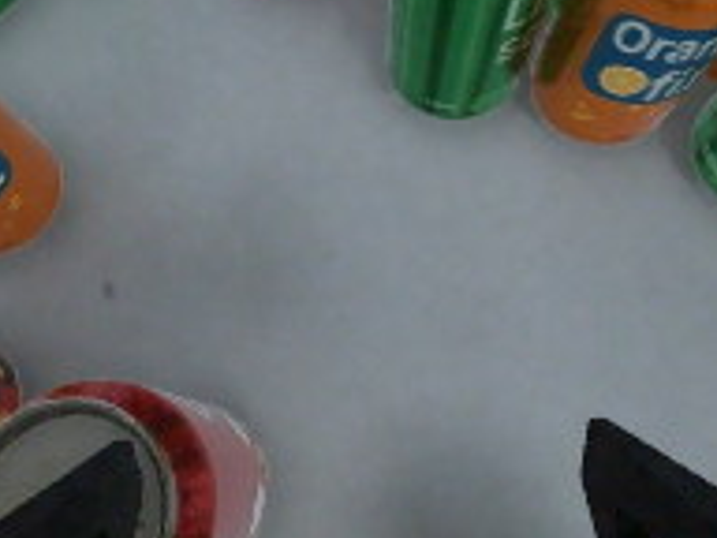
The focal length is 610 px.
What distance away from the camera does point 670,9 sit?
19.5cm

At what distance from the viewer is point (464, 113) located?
281 mm

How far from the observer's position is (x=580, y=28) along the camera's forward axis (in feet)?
0.750

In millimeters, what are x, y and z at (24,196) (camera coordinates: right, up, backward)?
(-140, 32, -253)

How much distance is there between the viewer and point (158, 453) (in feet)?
0.474

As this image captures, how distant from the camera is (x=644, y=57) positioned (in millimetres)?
219

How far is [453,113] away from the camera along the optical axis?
0.281m

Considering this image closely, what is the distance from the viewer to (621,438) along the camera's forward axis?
0.099 meters

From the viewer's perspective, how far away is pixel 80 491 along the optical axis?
0.302 feet

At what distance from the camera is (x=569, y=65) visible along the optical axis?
247 millimetres
